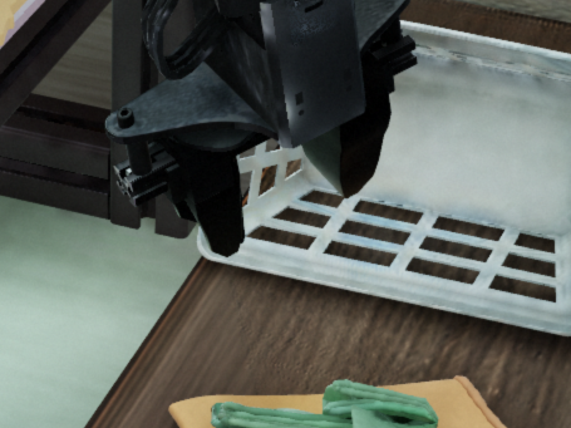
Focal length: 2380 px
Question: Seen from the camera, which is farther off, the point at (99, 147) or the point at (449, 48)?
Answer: the point at (99, 147)

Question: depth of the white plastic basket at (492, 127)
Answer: 90.3 cm

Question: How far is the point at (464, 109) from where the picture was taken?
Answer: 90.4 cm

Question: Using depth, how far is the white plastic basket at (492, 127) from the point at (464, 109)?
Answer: 1.2 cm

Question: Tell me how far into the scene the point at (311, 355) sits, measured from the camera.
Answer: 83.7 cm

